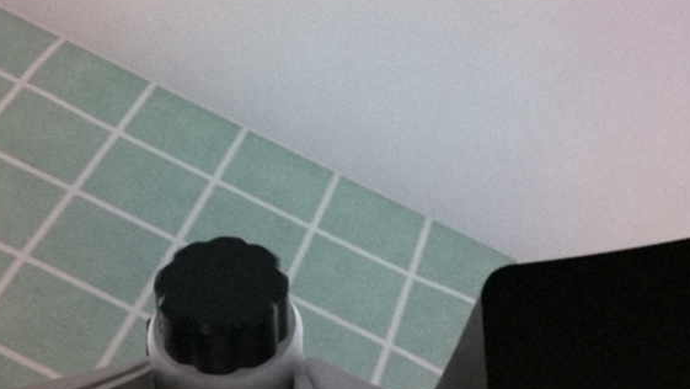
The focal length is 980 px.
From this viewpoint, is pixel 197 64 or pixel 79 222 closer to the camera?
pixel 79 222

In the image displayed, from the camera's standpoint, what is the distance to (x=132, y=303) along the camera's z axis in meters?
0.370

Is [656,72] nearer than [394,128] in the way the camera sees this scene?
Yes

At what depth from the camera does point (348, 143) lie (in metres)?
0.441

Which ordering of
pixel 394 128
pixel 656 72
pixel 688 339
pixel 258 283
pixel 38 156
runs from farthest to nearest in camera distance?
1. pixel 394 128
2. pixel 38 156
3. pixel 656 72
4. pixel 258 283
5. pixel 688 339

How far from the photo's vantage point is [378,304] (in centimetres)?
41.2

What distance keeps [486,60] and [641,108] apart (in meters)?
0.062

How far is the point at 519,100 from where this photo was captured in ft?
1.312

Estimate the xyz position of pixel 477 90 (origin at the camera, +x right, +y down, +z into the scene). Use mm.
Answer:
(54, -42, 403)

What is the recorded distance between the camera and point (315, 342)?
38.8 cm

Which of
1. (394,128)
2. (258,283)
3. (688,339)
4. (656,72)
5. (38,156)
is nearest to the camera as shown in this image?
(688,339)

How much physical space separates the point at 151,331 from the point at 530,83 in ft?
1.048

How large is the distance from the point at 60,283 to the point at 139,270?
3.1 centimetres

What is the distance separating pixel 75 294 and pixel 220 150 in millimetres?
103

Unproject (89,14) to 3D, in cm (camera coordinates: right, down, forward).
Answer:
(-11.6, -8.1, 43.7)

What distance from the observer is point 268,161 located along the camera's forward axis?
0.443 meters

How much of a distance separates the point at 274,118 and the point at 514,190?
11.1cm

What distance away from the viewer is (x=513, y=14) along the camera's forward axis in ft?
1.231

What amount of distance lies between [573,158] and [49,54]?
0.772 feet

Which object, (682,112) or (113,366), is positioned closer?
(113,366)

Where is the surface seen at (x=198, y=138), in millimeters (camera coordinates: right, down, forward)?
(-66, -25, 437)

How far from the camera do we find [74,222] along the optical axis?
1.263ft

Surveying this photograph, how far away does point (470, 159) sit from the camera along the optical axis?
0.427 meters
